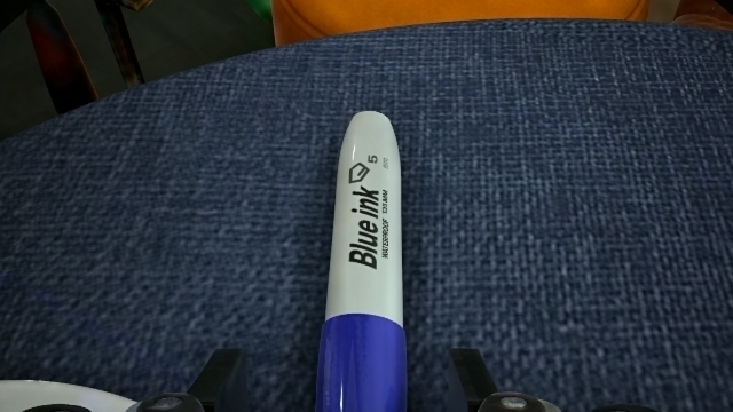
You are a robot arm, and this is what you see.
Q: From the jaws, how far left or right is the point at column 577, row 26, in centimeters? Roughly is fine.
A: right 9 centimeters
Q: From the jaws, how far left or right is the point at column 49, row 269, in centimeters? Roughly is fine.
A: left 9 centimeters
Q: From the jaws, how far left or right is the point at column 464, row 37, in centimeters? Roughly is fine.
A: right 4 centimeters
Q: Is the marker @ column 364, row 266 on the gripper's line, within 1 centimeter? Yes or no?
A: no
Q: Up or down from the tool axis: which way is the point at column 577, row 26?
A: up
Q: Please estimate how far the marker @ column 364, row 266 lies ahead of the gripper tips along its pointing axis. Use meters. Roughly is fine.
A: 0.02 meters
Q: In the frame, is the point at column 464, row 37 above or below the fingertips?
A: above
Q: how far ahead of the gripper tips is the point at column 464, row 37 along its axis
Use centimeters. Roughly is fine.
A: 13 centimeters
